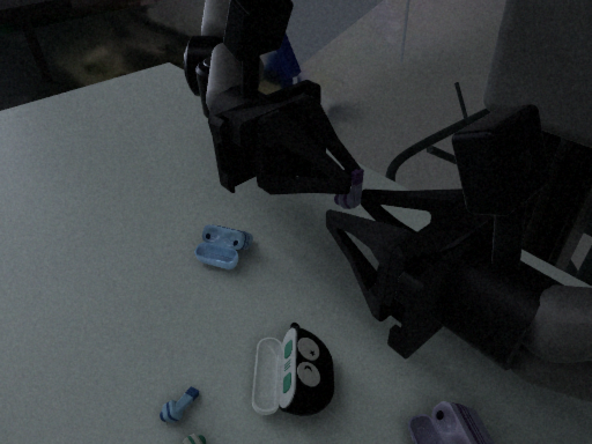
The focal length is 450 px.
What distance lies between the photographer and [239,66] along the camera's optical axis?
415 millimetres

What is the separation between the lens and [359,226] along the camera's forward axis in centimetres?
28.5

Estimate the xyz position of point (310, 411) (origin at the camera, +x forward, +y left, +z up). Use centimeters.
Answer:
(33.5, -1.1, -13.9)

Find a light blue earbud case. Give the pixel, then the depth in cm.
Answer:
(224, 253), 48.6 cm

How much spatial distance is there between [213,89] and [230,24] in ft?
0.269

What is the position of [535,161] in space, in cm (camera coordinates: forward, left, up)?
(21.5, -11.4, 2.9)

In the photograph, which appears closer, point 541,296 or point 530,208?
point 541,296

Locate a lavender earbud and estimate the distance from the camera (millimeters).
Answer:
[350, 201], 330 millimeters

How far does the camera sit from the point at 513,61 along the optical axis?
0.526m

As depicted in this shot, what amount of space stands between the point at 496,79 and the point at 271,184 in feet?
1.167

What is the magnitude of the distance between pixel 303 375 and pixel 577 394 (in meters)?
0.177

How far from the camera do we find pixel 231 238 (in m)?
0.482

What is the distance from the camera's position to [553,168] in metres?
0.664

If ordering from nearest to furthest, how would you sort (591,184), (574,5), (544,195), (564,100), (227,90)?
(227,90), (574,5), (564,100), (591,184), (544,195)

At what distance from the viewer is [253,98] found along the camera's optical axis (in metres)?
0.367

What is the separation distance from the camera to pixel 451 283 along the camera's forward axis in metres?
0.251

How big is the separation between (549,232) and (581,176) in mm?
111

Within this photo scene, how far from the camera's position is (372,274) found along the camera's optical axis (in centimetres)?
30.4

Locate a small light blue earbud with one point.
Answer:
(171, 411)

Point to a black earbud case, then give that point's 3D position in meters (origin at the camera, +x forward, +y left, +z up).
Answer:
(294, 383), at (0.335, 0.001, -0.119)
